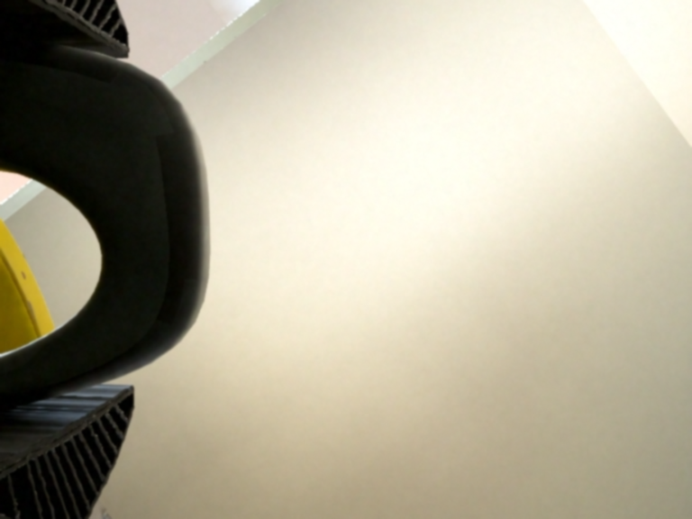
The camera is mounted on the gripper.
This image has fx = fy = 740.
Depth reading at the spot at pixel (x=40, y=86) (cm)?
Answer:
14.4 cm
In this picture, how far from the camera is the spot at pixel (x=104, y=177) (cm)?
Answer:
14.5 cm
Check whether the distance from the camera to the spot at pixel (x=111, y=186) exceeds 11 cm. Reply YES or NO.
Answer:
YES
In this picture, how far from the camera is the spot at pixel (x=174, y=339) (cm)?
Answer:
15.3 cm
Depth of the spot at pixel (x=2, y=277) from the viewer (cm)?
Answer:
24.5 cm
